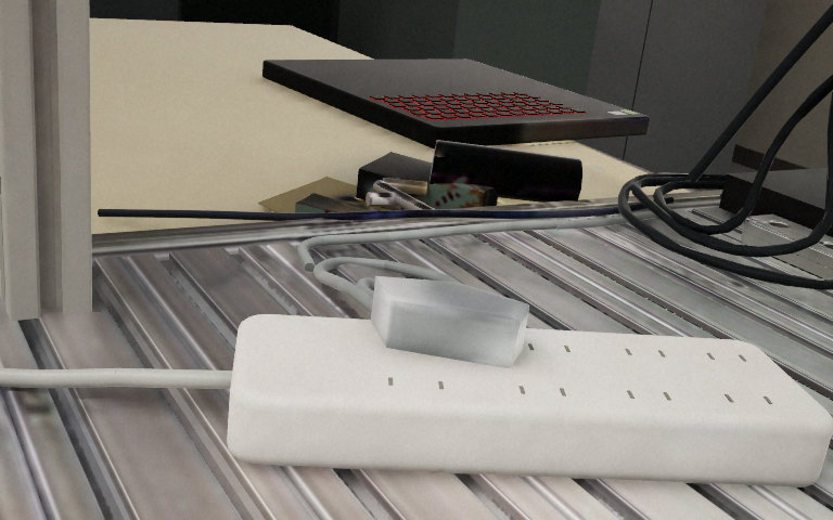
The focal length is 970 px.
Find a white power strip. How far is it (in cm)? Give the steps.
Pixel: (514, 400)
Endpoints: (233, 367), (805, 391)
Size in the image = √((805 − 233)² + (391 − 367)²) = 573 px
Physical size ≈ 22.5 cm
Depth = focal length × physical size / size in the image = 970 × 22.5 / 573 = 38.1 cm
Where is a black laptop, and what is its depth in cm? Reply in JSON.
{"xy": [530, 115], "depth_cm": 105.1}
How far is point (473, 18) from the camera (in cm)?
268.3
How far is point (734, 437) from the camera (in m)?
0.358
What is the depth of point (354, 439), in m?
0.344
